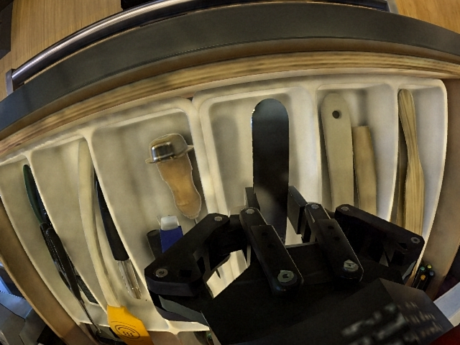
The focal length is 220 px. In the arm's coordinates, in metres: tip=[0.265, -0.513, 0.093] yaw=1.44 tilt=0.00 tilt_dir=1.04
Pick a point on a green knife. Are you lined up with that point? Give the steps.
Green knife: pixel (31, 184)
Where the gripper would land: (257, 174)
Gap right in the image ≈ -0.291 m
Gap up in the image ≈ 0.004 m
Image right, in the arm's axes = (cos(yaw), sin(yaw)) = (cos(1.44), sin(1.44)) = (0.130, 0.991)
Image up, in the arm's axes = (-sin(yaw), cos(yaw)) = (-0.991, 0.130)
Move = gap right × image right + gap up × image up = -0.291 × (0.130, 0.991) + 0.004 × (-0.991, 0.130) = (-0.042, -0.288) m
Goal = tip + move = (0.265, -0.513) + (-0.042, -0.288) = (0.223, -0.801) m
Distance to move = √((-0.042)² + (-0.288)²) = 0.291 m
Lined up (within 0.02 m)? 0.291 ≥ 0.02, so no
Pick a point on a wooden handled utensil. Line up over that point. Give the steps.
Wooden handled utensil: pixel (188, 205)
Where the gripper would land: (257, 174)
Gap right in the image ≈ -0.068 m
Gap up in the image ≈ -0.018 m
Image right, in the arm's axes = (cos(yaw), sin(yaw)) = (cos(1.44), sin(1.44)) = (0.130, 0.991)
Image up, in the arm's axes = (-sin(yaw), cos(yaw)) = (-0.991, 0.130)
Move = gap right × image right + gap up × image up = -0.068 × (0.130, 0.991) + (-0.018) × (-0.991, 0.130) = (0.009, -0.070) m
Goal = tip + move = (0.265, -0.513) + (0.009, -0.070) = (0.274, -0.583) m
Distance to move = √(0.009² + (-0.070)²) = 0.071 m
Already lined up (within 0.02 m)? 0.071 ≥ 0.02, so no
